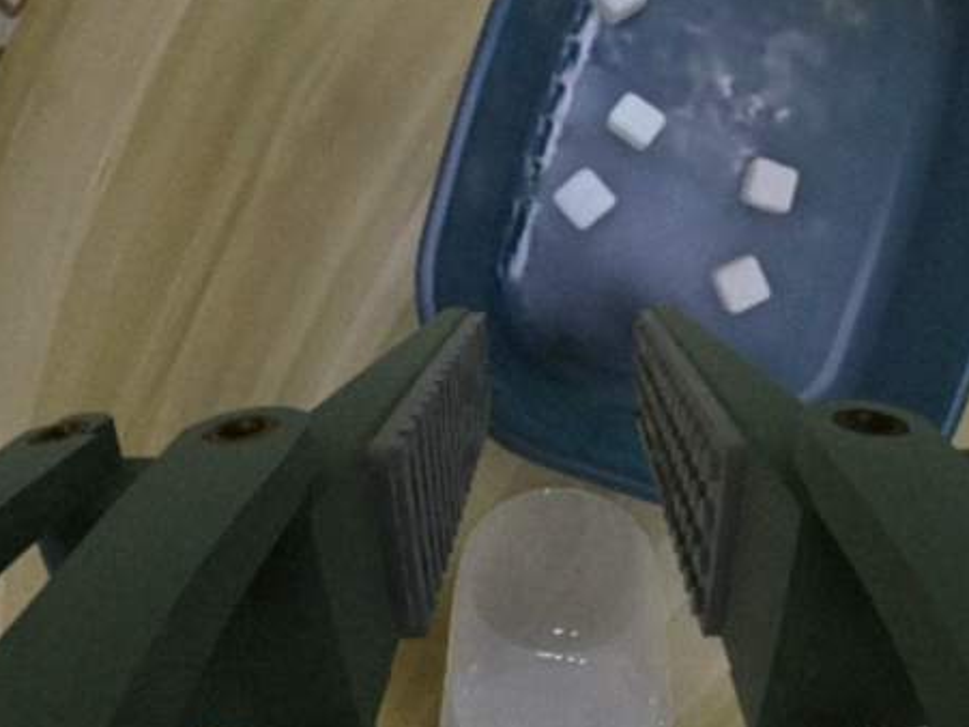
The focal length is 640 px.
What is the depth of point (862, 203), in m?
0.209
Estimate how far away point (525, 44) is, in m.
0.163
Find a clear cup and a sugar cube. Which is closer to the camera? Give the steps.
Clear cup: at (570, 650), depth ≈ 15.6 cm
Sugar cube: at (761, 177), depth ≈ 19.5 cm
Compare the depths: 15.6 < 19.5
Closer: clear cup
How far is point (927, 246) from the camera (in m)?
0.193
